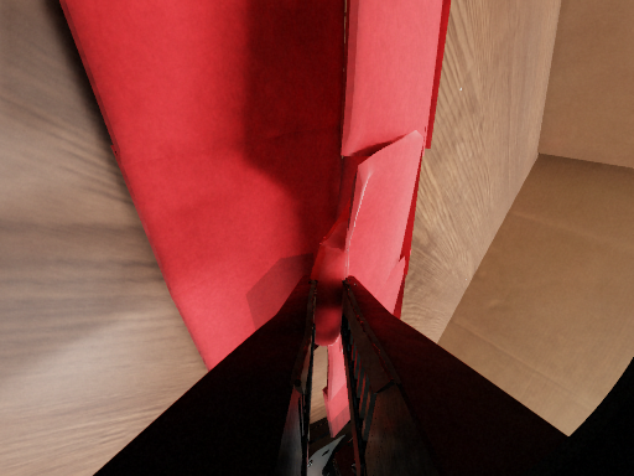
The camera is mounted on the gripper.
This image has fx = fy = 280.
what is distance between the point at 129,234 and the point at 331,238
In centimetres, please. 9.9
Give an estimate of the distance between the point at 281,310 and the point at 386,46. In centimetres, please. 9.1
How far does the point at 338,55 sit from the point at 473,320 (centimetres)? 87.4
